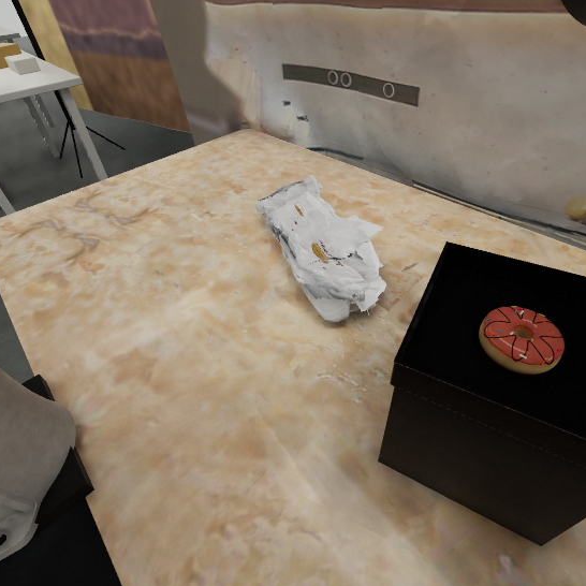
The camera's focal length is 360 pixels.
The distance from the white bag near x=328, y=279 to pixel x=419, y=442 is 26 cm.
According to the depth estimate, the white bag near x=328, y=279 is 52 cm from the camera.
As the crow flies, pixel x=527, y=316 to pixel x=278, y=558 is 29 cm.
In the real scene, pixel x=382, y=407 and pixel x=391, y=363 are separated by 6 cm, point to point.
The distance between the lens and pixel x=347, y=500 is 35 cm.
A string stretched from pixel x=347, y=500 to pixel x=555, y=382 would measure 21 cm.
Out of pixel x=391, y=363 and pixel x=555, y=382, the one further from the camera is pixel x=391, y=363.
